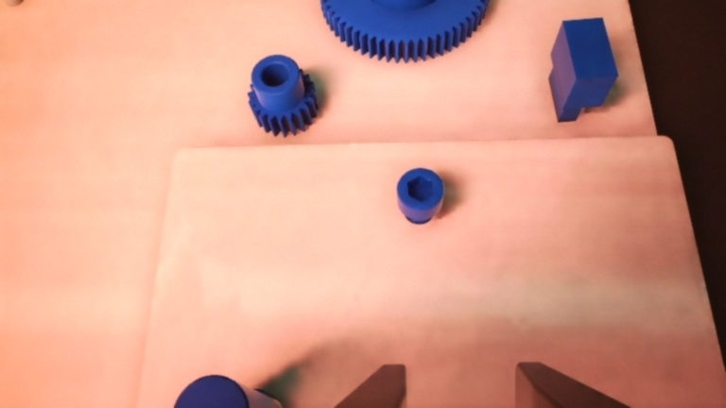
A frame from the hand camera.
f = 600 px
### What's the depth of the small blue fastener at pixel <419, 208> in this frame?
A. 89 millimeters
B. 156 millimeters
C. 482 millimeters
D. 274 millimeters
B.

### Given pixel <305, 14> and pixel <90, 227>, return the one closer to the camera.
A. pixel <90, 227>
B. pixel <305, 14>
A.

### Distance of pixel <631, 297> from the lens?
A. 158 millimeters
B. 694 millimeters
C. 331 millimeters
A.

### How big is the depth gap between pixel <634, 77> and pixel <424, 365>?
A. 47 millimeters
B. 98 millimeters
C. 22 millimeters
A.

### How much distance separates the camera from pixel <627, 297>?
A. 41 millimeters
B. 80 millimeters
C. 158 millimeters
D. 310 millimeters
C.

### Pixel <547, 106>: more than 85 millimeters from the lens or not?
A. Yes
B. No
A.

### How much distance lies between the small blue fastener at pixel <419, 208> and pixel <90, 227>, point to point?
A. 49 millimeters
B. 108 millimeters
B.

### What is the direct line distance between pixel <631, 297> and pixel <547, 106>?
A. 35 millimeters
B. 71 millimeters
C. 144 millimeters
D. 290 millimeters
B.

